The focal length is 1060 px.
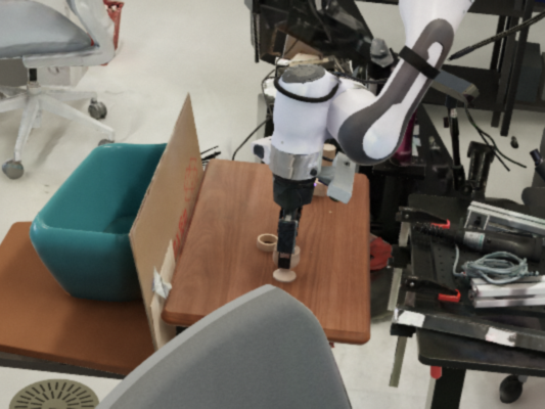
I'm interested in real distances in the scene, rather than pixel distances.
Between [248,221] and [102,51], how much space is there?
1.766 m

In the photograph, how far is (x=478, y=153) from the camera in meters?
2.384

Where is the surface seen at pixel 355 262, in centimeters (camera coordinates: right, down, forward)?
(15.2, 10.6, 195.3)

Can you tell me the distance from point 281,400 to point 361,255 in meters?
0.767

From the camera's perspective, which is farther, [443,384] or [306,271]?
[443,384]

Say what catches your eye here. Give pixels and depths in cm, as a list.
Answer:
- corded black cylinder [490, 243]: 204.0 cm
- white-framed chair [94, 19]: 357.9 cm
- cardboard backdrop [151, 238]: 179.2 cm
- long dark angled strip [430, 320]: 183.9 cm

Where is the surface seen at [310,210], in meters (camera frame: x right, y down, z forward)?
(0.075, 0.011, 2.116)

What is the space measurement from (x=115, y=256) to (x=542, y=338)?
2.514ft

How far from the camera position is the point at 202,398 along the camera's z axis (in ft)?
3.725

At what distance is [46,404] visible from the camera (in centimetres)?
267.6

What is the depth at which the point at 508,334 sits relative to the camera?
5.934 ft

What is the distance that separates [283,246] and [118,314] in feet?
1.318

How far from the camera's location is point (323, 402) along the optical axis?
127.6cm

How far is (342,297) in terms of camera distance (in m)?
1.847

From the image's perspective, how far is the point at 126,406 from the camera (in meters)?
1.037

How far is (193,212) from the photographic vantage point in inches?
81.76

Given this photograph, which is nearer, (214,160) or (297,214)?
(297,214)

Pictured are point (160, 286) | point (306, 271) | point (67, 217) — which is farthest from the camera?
point (67, 217)
